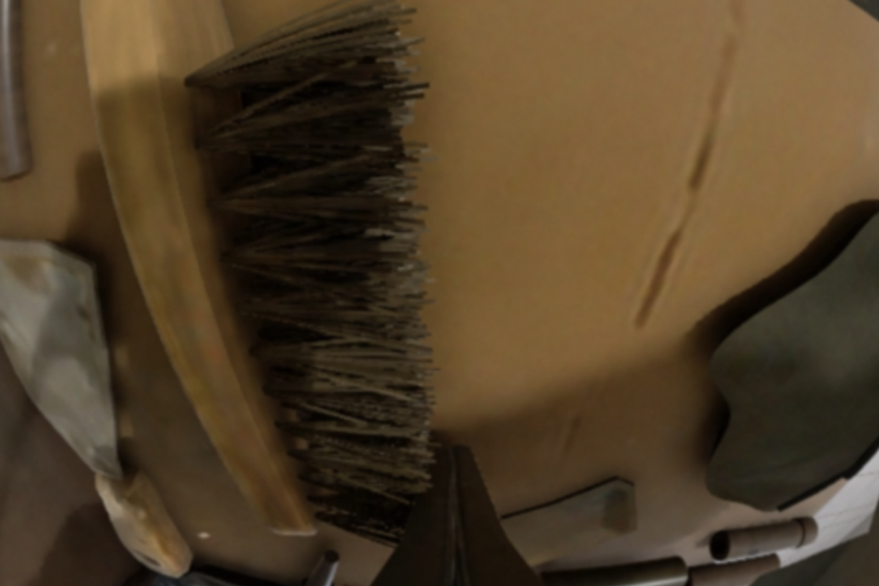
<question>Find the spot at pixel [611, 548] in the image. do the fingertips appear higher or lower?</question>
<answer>higher</answer>
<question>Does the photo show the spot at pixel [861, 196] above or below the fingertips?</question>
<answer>above</answer>
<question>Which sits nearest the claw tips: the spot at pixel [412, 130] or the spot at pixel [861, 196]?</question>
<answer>spot at pixel [412, 130]</answer>
